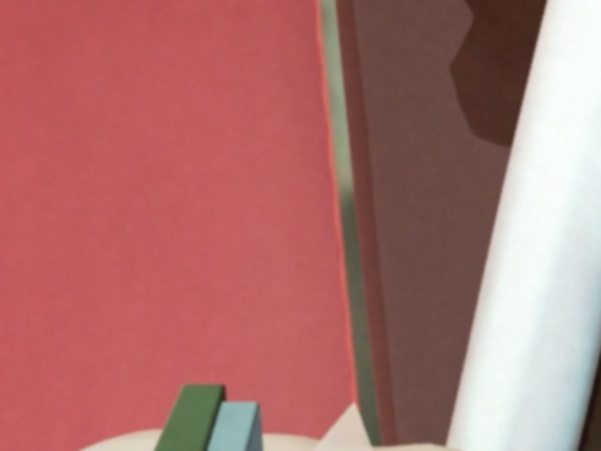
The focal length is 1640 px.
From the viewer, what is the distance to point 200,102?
823 mm

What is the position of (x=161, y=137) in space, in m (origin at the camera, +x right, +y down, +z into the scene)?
(-0.067, -0.043, 0.806)

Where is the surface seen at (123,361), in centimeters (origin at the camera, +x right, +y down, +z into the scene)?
(-7.9, 6.1, 76.1)

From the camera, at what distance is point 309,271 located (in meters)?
0.820

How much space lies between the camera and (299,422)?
0.790m

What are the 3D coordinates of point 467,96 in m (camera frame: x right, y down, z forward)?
(0.071, -0.055, 0.702)

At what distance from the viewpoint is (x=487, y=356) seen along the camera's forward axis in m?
0.580

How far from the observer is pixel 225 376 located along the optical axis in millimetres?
781

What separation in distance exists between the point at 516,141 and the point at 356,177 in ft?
0.749

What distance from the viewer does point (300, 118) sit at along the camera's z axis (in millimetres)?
848

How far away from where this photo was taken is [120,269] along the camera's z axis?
2.542 feet

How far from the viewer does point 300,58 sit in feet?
2.821

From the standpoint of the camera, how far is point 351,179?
845 millimetres
